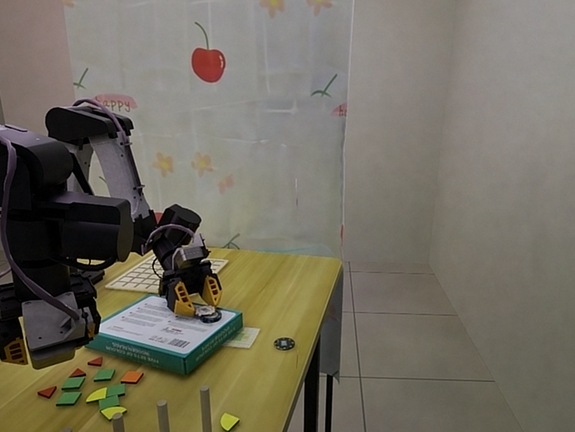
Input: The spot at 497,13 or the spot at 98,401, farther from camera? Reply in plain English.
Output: I think the spot at 497,13.
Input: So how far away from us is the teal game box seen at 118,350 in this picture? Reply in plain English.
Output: Depth: 783 mm.
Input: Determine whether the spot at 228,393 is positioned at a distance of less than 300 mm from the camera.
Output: no
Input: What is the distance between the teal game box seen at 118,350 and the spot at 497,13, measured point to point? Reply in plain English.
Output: roughly 2100 mm
